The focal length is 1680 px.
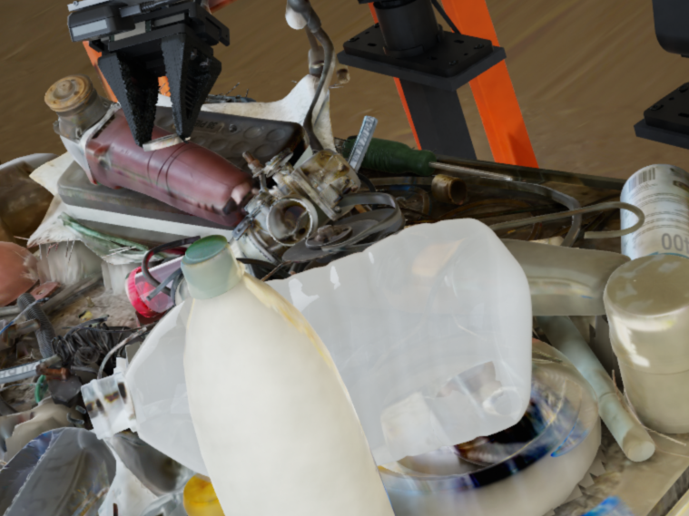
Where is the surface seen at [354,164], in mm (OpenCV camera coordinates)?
(9, -88, 1577)

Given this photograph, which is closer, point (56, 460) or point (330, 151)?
point (56, 460)

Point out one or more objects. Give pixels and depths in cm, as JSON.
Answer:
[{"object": "beige cylinder", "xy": [668, 360], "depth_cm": 116.2}, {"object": "grey carburetor", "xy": [317, 178], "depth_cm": 145.8}, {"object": "round ring", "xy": [537, 411], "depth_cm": 118.3}]

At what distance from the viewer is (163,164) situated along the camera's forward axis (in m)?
1.554

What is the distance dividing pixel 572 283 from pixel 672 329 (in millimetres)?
104

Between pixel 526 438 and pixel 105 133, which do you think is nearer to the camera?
pixel 526 438

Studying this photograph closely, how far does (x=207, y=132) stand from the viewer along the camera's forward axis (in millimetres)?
1656

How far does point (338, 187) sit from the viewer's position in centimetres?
145.6

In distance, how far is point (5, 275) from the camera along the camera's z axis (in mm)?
1682

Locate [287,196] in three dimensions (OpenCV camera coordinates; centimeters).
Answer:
(-4.9, -5.3, 144.4)

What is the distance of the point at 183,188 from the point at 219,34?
0.660 ft

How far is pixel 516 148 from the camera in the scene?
2544 millimetres

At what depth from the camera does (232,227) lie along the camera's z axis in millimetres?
1561

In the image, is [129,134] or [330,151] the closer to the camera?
[330,151]

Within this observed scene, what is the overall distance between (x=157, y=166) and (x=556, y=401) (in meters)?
0.523

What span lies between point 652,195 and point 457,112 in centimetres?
59.1

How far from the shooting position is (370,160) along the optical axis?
1.674 m

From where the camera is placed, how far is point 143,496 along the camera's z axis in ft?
4.003
